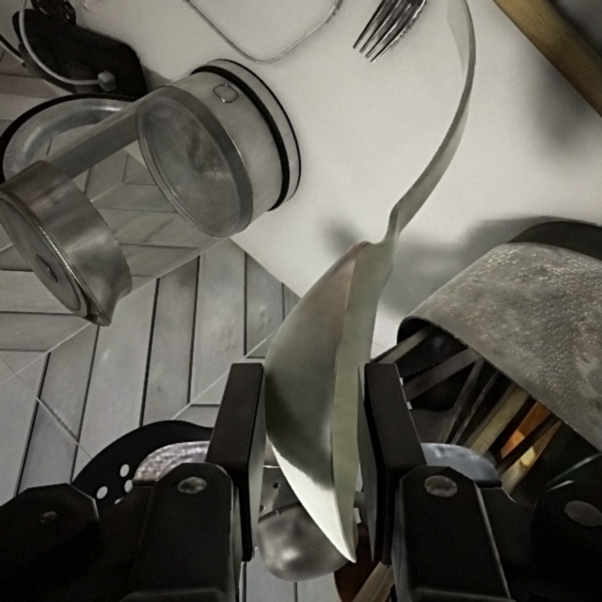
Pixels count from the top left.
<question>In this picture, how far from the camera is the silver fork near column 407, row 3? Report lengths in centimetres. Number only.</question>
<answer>34.5</answer>
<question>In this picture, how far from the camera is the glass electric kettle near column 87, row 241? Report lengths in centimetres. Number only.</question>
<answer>40.1</answer>
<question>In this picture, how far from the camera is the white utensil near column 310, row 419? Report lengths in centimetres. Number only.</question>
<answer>10.2</answer>
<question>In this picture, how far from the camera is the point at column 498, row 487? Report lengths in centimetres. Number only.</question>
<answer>8.7</answer>
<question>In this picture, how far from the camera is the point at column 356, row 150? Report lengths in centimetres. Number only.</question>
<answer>45.8</answer>
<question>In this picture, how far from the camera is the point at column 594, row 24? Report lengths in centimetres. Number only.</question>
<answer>28.8</answer>
